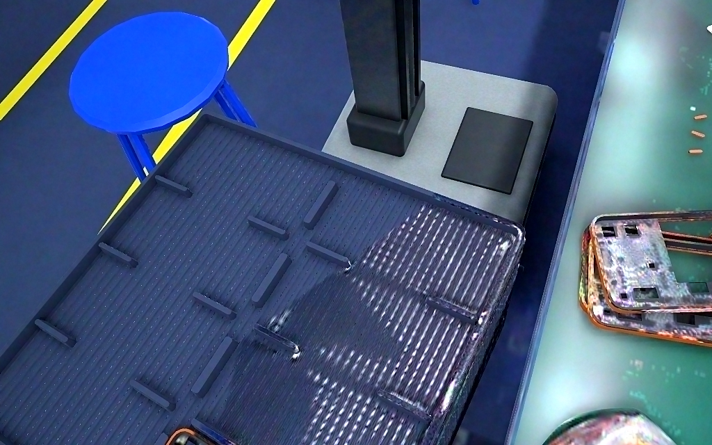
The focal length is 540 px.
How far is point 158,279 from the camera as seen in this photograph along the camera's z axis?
0.513 m

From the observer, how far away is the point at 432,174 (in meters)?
1.154

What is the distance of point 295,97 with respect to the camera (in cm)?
158.5

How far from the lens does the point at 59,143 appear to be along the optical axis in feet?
5.228

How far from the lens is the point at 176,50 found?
102.5cm

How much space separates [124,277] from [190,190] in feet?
0.354

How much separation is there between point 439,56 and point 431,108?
0.434 meters

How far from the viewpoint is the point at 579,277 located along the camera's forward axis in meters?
0.424

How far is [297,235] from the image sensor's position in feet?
1.694

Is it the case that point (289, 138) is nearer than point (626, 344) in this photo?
No

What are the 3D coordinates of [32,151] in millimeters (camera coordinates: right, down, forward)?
(-950, -209, 1590)

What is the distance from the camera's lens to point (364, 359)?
1.458ft

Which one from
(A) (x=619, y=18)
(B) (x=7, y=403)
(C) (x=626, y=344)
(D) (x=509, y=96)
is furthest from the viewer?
(D) (x=509, y=96)

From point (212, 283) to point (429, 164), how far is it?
0.749m

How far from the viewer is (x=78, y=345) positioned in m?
0.489

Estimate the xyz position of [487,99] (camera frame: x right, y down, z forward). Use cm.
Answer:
(30.2, -28.3, 124.1)

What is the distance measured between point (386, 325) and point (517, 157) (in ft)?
2.585

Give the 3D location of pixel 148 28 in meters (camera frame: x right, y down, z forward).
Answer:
(-0.408, -0.381, 1.065)

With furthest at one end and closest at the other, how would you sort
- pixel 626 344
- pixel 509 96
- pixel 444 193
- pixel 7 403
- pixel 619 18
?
1. pixel 509 96
2. pixel 444 193
3. pixel 619 18
4. pixel 7 403
5. pixel 626 344

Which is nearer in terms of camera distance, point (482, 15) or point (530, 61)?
point (530, 61)

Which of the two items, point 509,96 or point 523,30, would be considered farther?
point 523,30

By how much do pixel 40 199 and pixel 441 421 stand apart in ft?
4.761

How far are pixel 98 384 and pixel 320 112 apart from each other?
1178mm
